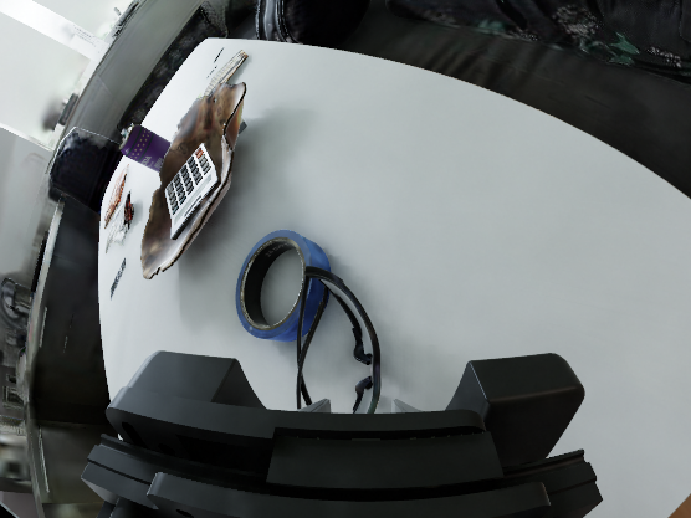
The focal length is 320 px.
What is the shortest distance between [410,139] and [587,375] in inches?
8.72

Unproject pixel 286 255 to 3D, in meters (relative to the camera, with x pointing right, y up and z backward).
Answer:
(-0.055, 0.004, -0.301)

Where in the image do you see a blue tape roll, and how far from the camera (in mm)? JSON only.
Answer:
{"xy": [254, 259], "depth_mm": 290}

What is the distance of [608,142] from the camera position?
1.082 ft

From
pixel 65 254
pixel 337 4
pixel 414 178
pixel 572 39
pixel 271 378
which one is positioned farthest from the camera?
pixel 65 254

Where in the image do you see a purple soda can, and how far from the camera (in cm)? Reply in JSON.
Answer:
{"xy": [151, 153], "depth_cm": 51.0}

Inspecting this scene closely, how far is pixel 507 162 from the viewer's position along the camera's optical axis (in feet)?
0.669

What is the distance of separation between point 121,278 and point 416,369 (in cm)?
67.7

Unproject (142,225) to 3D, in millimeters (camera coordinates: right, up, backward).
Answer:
(-433, 72, -596)

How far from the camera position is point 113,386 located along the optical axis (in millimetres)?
504

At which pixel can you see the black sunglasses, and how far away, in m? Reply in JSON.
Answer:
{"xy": [368, 386], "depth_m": 0.202}

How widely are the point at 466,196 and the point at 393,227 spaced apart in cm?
6.0

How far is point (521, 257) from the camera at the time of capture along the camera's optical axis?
182mm

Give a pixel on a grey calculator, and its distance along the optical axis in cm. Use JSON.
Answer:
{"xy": [185, 186], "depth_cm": 41.7}

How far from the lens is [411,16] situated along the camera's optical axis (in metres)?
0.627

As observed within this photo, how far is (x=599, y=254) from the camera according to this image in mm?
153

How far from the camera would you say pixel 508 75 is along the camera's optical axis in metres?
0.449

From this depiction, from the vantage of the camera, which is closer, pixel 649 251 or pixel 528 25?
pixel 649 251

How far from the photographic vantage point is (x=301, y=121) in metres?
0.358

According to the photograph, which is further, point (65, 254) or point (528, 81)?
point (65, 254)

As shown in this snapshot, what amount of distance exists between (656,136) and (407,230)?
0.427 m
